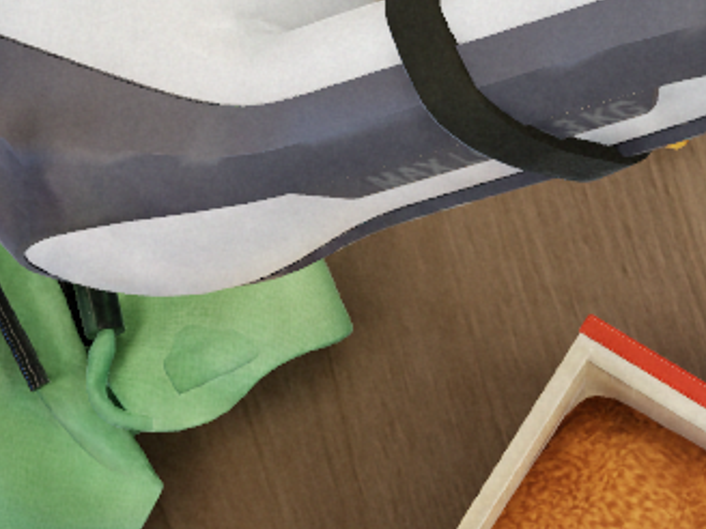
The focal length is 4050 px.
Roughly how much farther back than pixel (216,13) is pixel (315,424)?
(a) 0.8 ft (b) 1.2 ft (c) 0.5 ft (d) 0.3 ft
(b)

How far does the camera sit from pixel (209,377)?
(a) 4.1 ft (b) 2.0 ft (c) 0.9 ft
(a)

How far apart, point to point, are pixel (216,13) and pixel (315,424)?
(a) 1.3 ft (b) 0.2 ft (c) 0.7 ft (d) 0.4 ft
(a)

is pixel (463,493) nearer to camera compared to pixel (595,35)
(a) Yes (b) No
(b)

